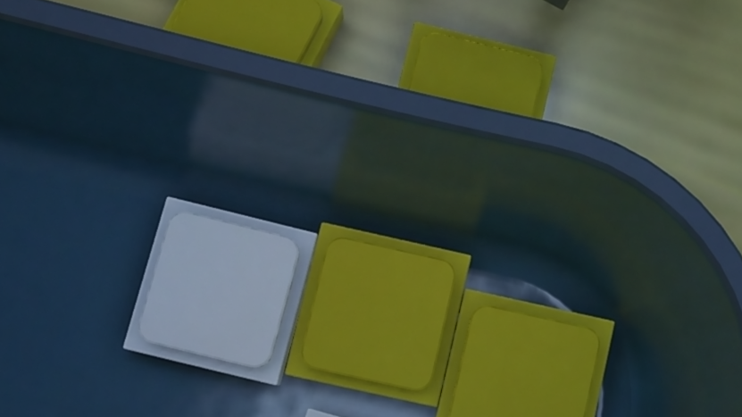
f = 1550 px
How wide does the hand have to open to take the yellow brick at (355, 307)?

3.1 cm

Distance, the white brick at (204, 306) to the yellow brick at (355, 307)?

3.0 cm

